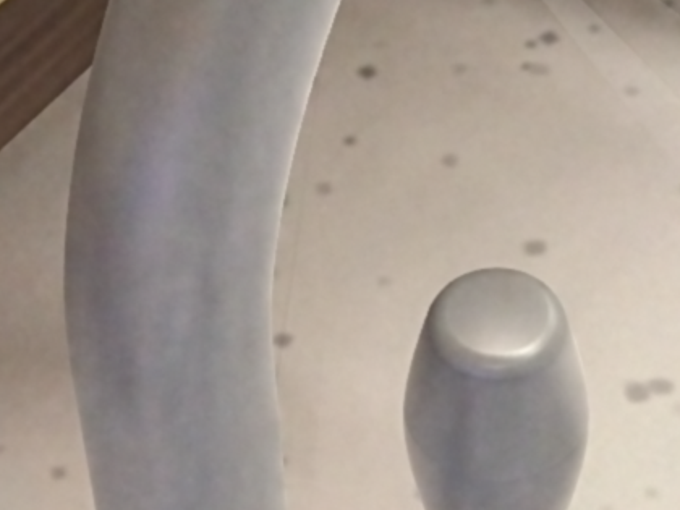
Input: Depth reading at the tap lever near (527, 462)?
Output: I'd say 0.337m.
Input: what depth is point (622, 489) at
Output: Depth: 0.439m.
Input: Please verify whether the lens is less than 0.1m from the tap spout near (138, 245).
Output: No
Input: does point (123, 292) exceed 0.6m in distance from the camera
Output: No
Input: I'd like to know which is nearer the camera: point (255, 89) or point (468, 232).
Output: That would be point (255, 89).
Input: Along the viewing direction, how far away is point (235, 355)?
Output: 0.261m.
